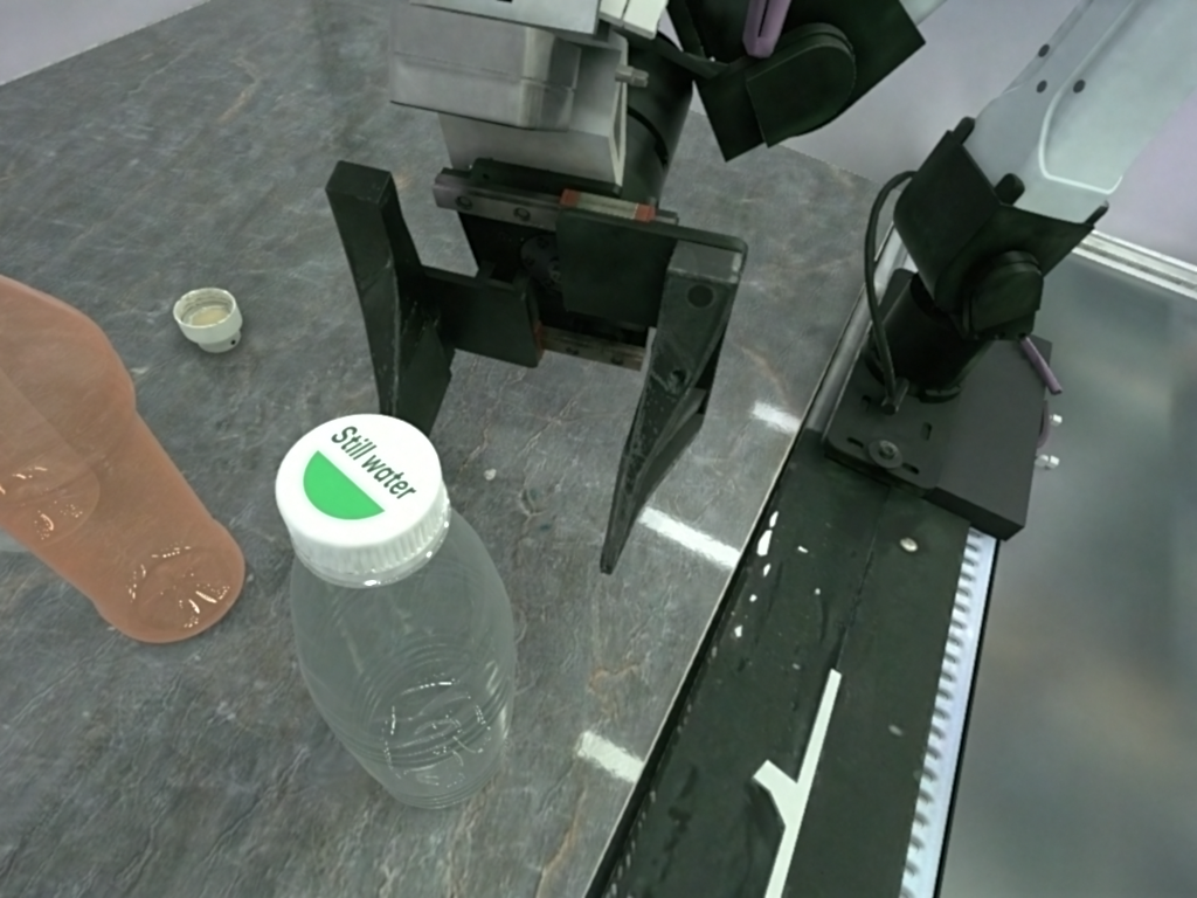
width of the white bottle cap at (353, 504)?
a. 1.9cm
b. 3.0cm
b
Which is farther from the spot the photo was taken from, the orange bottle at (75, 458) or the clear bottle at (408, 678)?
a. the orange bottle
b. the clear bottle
a
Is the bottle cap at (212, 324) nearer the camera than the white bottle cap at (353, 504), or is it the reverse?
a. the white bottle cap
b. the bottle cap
a
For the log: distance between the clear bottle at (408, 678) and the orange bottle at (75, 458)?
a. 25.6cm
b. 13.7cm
b
